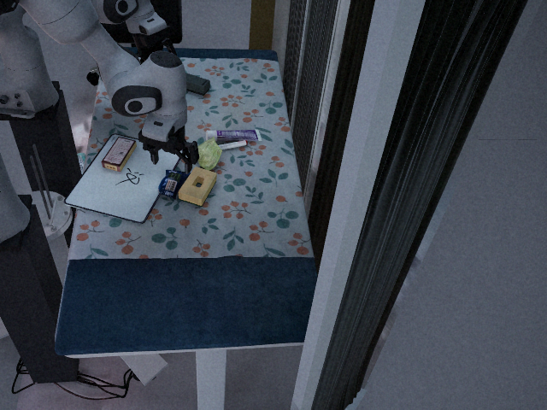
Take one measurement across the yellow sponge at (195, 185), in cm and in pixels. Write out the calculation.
Physical size ~ 7.3 cm
Opposite edges: (186, 180), (209, 192)
Size in the image = sqrt((209 - 186)**2 + (192 - 180)**2) = 26 px
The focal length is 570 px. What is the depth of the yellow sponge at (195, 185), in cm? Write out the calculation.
Distance = focal length * physical size / size in the image = 570 * 7.3 / 26 = 160.0 cm
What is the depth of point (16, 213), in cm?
139.4
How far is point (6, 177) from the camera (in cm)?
132.8
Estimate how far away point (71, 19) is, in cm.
107.1
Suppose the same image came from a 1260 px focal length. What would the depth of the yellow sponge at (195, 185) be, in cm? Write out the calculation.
Distance = focal length * physical size / size in the image = 1260 * 7.3 / 26 = 353.8 cm
